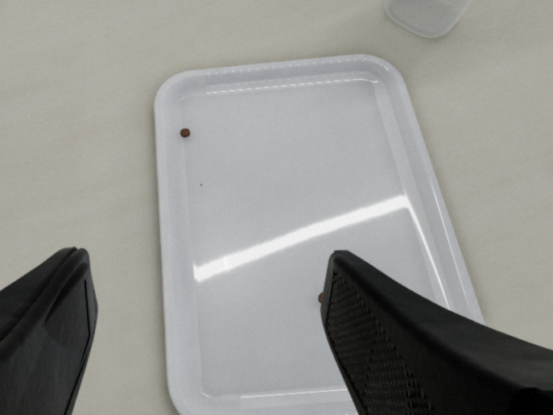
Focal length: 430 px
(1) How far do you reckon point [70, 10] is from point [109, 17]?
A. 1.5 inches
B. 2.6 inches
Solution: A.
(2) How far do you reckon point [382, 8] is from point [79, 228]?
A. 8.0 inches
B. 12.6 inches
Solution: B.
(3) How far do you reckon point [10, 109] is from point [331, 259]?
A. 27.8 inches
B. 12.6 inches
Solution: B.
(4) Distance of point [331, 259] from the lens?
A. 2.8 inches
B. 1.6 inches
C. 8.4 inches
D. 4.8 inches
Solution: D.
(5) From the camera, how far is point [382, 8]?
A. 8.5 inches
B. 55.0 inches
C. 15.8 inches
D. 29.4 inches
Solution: C.
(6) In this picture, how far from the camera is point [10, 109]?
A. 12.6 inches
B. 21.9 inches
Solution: A.
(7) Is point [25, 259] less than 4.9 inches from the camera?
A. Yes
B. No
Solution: B.
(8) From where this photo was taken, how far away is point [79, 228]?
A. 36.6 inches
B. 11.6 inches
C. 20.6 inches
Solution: B.
